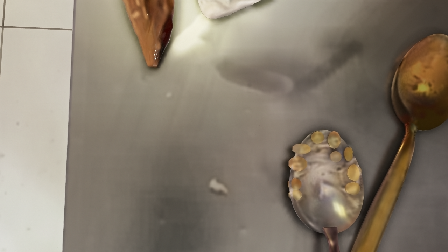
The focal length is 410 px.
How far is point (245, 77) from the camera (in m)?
0.265
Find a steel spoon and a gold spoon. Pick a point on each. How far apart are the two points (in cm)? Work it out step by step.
Steel spoon: at (319, 165), depth ≈ 26.3 cm
Gold spoon: at (427, 99), depth ≈ 27.8 cm
Offset in the image plane ≈ 8.7 cm
Depth offset = 27.8 - 26.3 = 1.5 cm
Distance = √(offset in the image plane² + depth offset²) = √(8.7² + 1.5²) = 8.8 cm
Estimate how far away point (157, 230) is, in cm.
24.8
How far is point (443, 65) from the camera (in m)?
0.280
